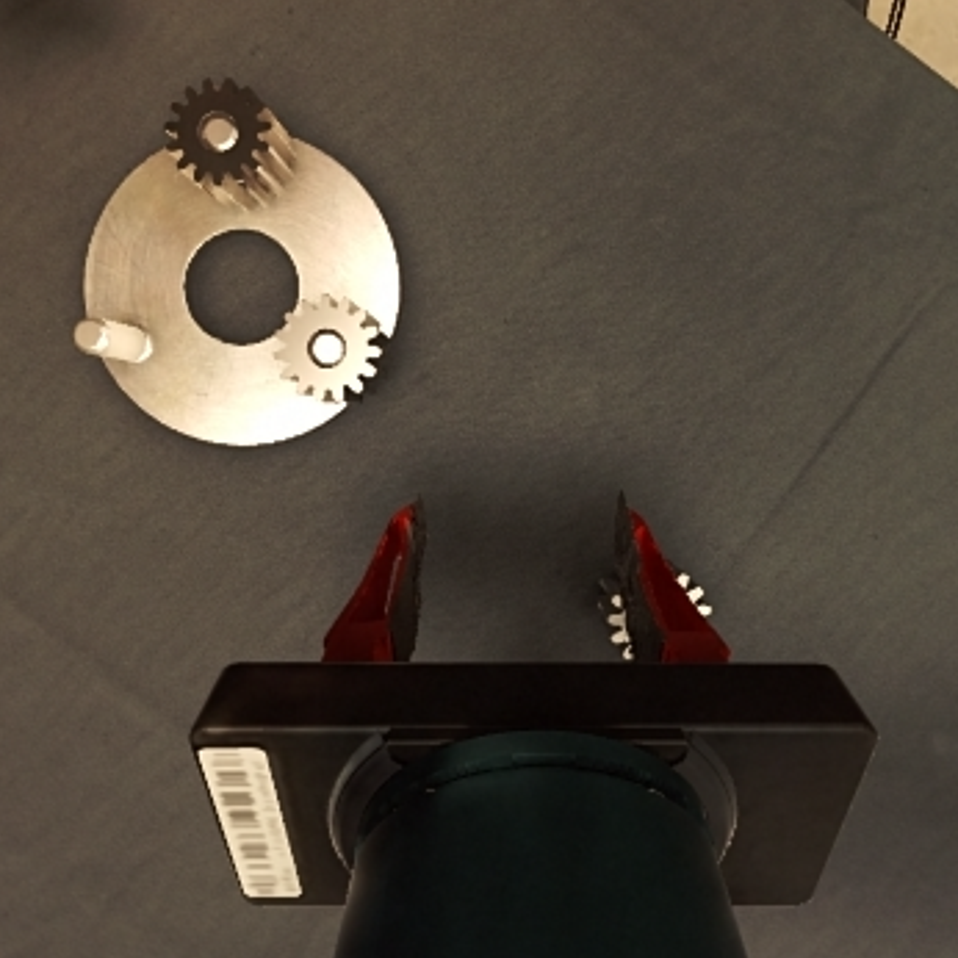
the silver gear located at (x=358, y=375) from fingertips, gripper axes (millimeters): left: 61, up: 29, forward: 55
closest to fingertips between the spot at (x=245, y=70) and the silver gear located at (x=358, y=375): silver gear located at (x=358, y=375)
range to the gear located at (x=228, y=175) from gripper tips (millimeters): 174
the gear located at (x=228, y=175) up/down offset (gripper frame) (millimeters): up: 100
